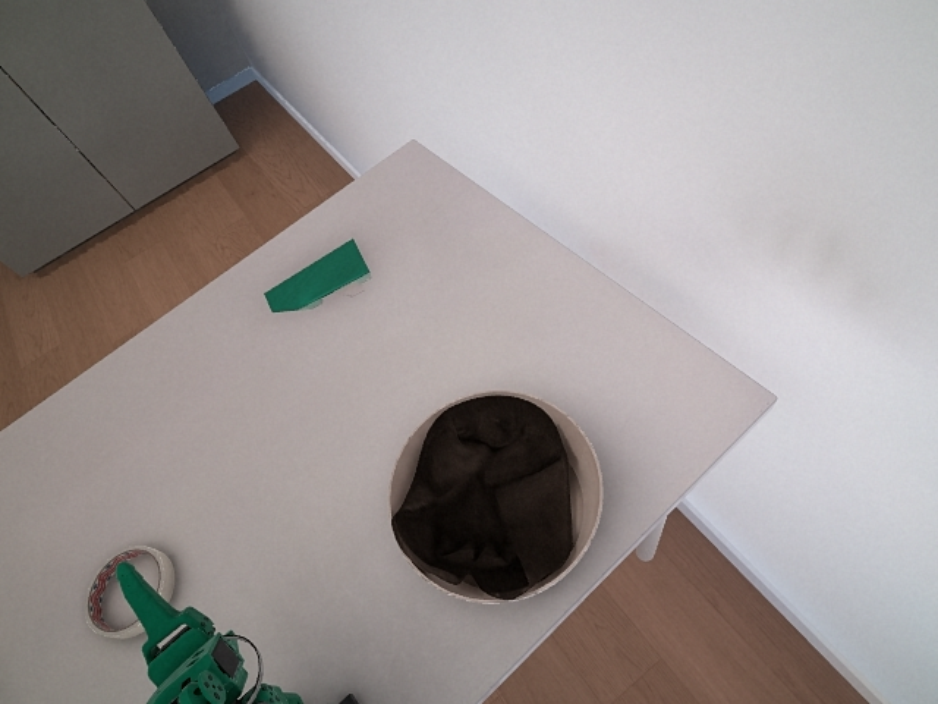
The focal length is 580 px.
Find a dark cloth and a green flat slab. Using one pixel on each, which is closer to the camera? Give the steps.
Dark cloth: pixel (488, 456), depth ≈ 61.9 cm
Green flat slab: pixel (340, 267), depth ≈ 82.2 cm
Depths: 61.9 < 82.2
Closer to the camera: dark cloth
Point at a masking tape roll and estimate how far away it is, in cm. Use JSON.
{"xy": [163, 563], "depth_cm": 62.5}
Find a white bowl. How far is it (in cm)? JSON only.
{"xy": [584, 487], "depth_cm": 58.7}
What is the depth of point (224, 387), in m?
0.755
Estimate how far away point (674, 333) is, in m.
0.669
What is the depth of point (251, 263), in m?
0.867
